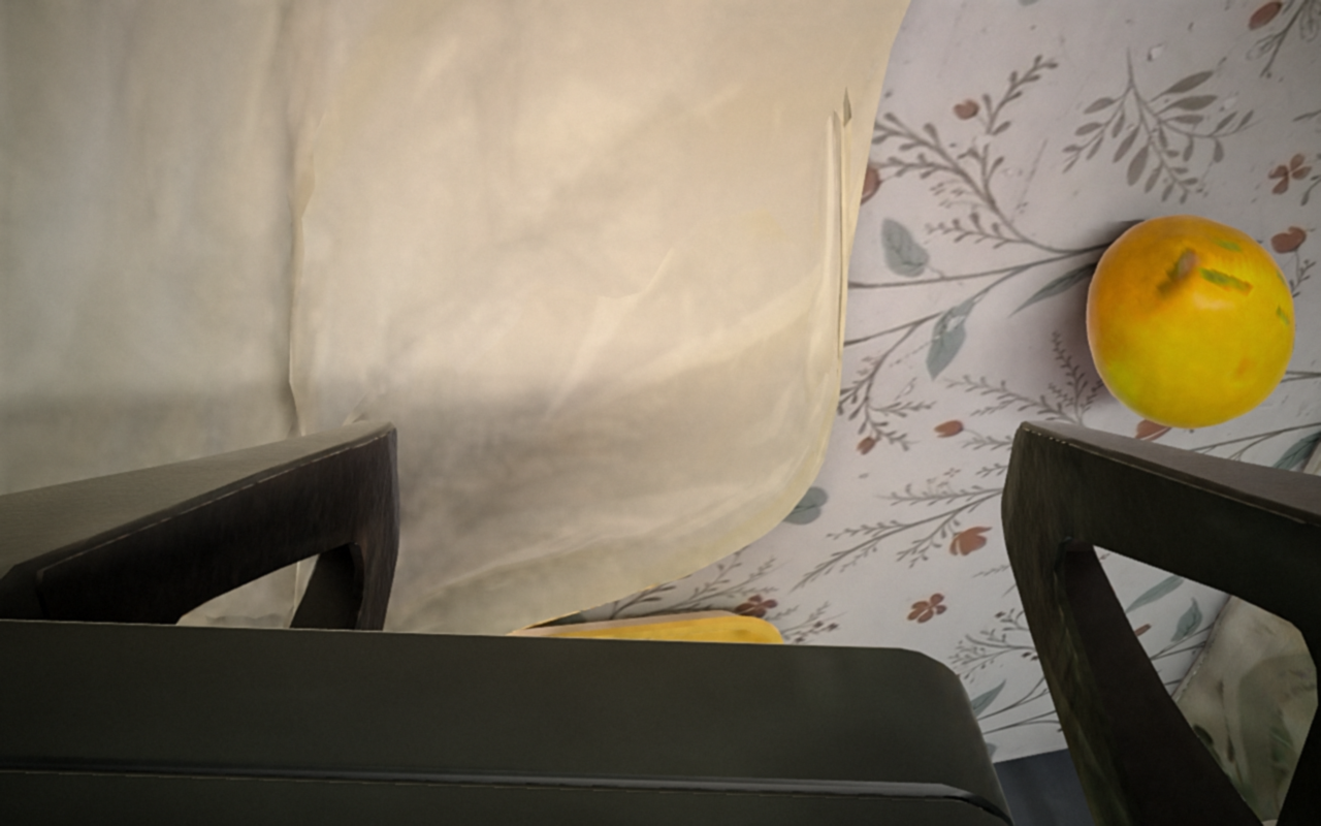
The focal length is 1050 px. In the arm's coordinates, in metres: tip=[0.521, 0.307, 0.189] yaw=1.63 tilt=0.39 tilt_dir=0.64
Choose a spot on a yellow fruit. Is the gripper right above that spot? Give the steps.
Yellow fruit: at (1200, 337)
Where the gripper would land: (576, 106)
Offset right in the image ≈ 0.144 m
Offset up in the image ≈ -0.069 m
Image right, in the arm's axes = (cos(yaw), sin(yaw)) = (cos(1.63), sin(1.63)) = (-0.059, 0.998)
Image up, in the arm's axes = (-sin(yaw), cos(yaw)) = (-0.998, -0.059)
Move = offset right × image right + offset up × image up = 0.144 × (-0.059, 0.998) + (-0.069) × (-0.998, -0.059) = (0.060, 0.148) m
Target = tip + move = (0.521, 0.307) + (0.060, 0.148) = (0.581, 0.455) m
Distance to move = √(0.060² + 0.148²) = 0.160 m
Lined up (within 0.02 m)? 0.160 ≥ 0.02, so no
